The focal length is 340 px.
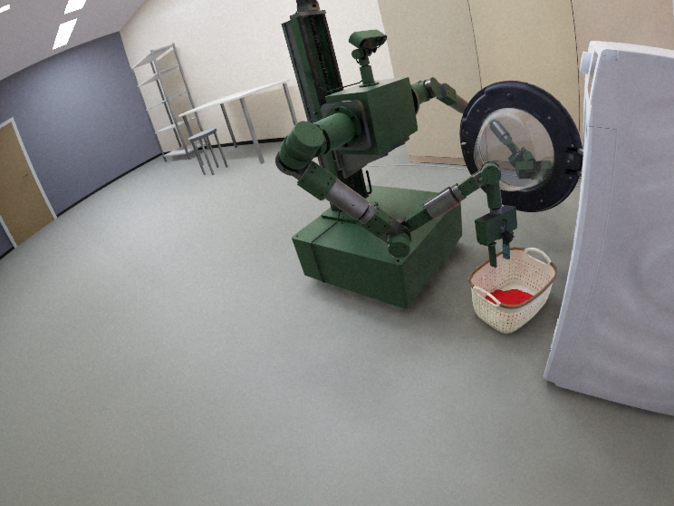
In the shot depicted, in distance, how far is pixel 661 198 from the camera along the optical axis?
40.0 cm

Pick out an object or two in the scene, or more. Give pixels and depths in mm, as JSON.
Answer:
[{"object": "laundry basket", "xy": [551, 268], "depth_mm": 1005}]

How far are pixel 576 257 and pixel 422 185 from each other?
1.556 meters

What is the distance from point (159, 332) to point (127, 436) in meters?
0.564

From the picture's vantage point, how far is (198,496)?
754 millimetres

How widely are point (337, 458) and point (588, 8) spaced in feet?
7.410

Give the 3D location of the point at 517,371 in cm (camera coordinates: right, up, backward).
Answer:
(53.4, -34.9, -88.2)

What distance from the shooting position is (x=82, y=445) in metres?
0.930

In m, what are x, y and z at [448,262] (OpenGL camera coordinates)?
(0.467, -0.039, -1.389)

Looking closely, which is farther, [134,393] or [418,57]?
[418,57]

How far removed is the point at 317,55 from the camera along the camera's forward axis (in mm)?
1102

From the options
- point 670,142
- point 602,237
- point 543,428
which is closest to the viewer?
point 670,142

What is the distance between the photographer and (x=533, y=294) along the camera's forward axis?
1.107m

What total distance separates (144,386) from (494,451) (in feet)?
4.107

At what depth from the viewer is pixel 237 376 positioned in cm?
112.9

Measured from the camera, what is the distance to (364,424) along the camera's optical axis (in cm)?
87.8

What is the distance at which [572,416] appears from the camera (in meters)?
0.702
